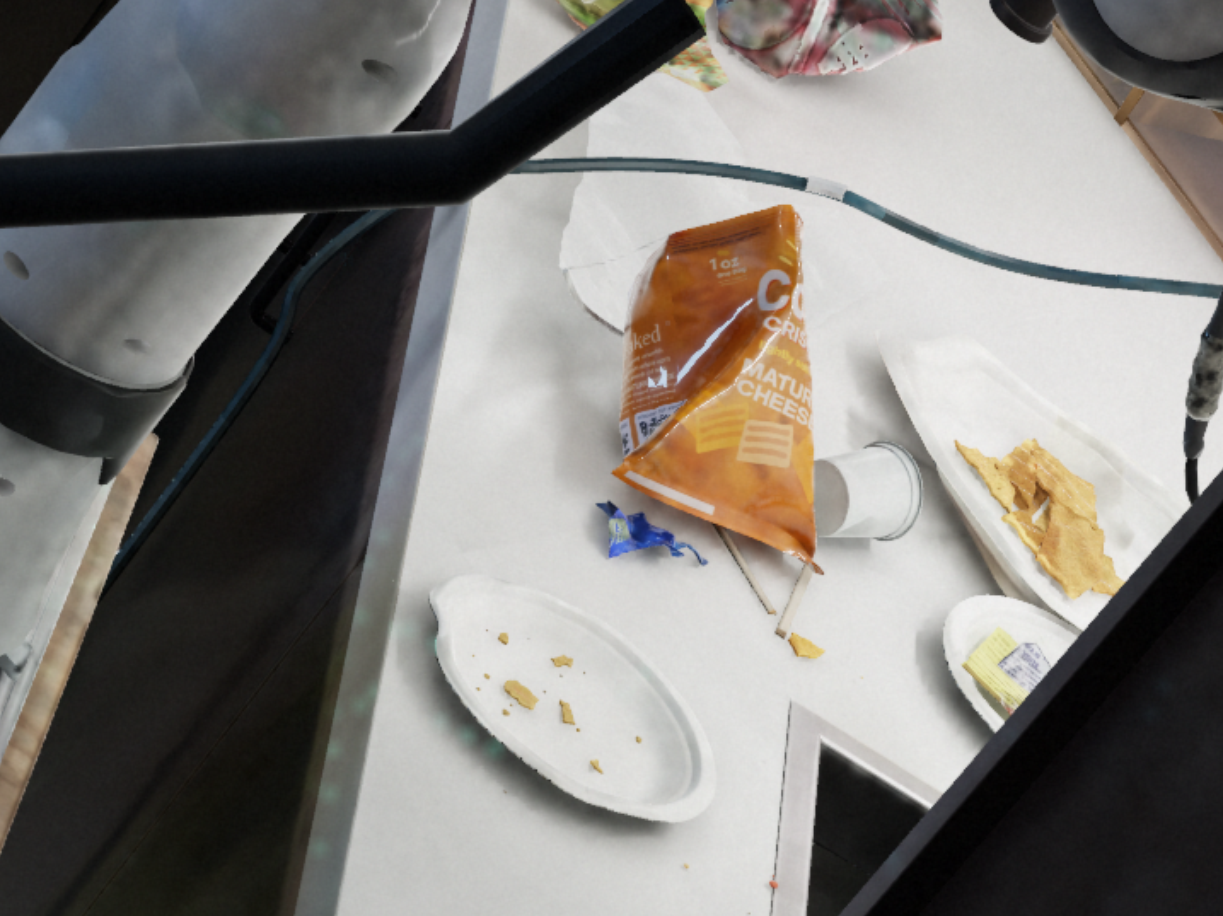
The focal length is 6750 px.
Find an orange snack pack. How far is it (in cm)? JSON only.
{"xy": [720, 388], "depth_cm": 310.9}
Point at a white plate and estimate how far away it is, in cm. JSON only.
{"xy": [662, 787], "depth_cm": 293.9}
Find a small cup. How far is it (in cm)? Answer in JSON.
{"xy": [850, 483], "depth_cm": 319.5}
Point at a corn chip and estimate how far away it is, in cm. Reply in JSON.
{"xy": [1065, 558], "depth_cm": 334.4}
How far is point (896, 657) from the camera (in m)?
3.176
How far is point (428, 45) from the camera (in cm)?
245.9
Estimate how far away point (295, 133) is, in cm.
246.9
